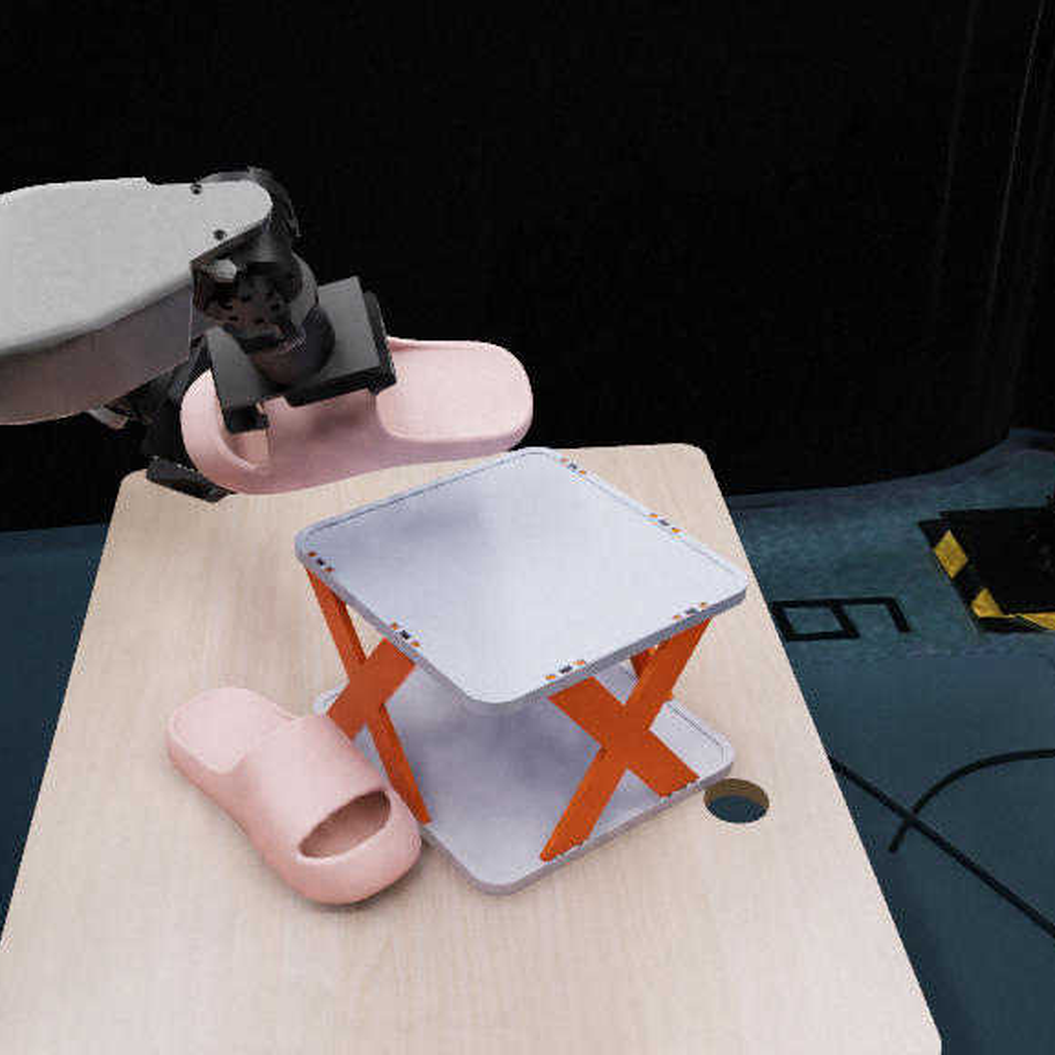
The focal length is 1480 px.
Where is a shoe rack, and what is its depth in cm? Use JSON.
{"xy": [524, 663], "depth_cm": 97.6}
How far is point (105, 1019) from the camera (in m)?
0.94
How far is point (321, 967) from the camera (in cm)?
97.7
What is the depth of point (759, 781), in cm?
113.7
